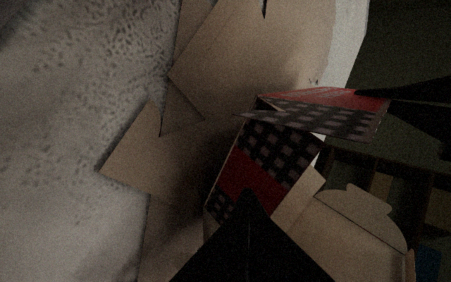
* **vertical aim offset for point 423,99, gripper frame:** up: 32 millimeters
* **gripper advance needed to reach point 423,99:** 74 millimeters
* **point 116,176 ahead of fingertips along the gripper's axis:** 24 millimeters
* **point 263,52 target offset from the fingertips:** right: 20 millimeters; up: 52 millimeters; forward: 182 millimeters
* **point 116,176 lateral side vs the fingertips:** left
